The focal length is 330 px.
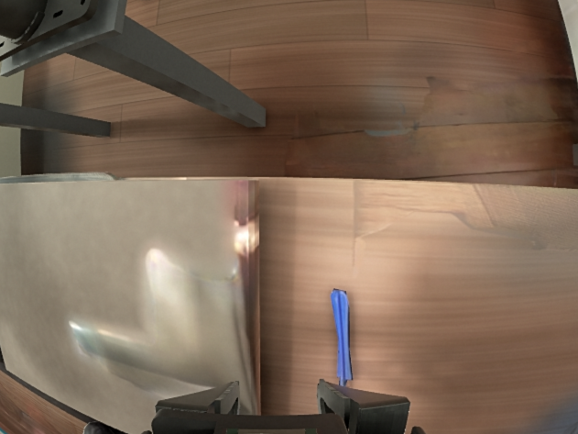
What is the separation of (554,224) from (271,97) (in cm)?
90.4

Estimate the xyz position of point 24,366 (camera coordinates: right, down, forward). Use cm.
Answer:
(-31.7, 18.7, 28.4)

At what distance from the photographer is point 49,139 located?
1192 mm

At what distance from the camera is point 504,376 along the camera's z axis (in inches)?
8.02

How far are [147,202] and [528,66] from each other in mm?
1134

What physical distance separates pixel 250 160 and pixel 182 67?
526 millimetres

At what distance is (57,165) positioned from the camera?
1.192 m

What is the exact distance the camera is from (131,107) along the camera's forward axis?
42.57 inches

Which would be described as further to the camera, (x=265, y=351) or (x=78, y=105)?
(x=78, y=105)

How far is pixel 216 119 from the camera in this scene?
3.339 feet

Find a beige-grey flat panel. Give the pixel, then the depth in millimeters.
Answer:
(84, 313), 247 millimeters

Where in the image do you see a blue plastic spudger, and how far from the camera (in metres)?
[340,299], 0.220 metres

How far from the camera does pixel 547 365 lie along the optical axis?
7.67 inches

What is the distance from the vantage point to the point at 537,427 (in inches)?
7.84

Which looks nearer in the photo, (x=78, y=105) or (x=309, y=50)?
(x=309, y=50)

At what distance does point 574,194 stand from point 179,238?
28.9cm

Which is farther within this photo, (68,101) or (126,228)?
(68,101)

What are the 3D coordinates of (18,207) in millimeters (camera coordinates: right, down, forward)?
(-274, -7, 259)

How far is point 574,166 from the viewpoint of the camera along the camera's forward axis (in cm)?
79.0
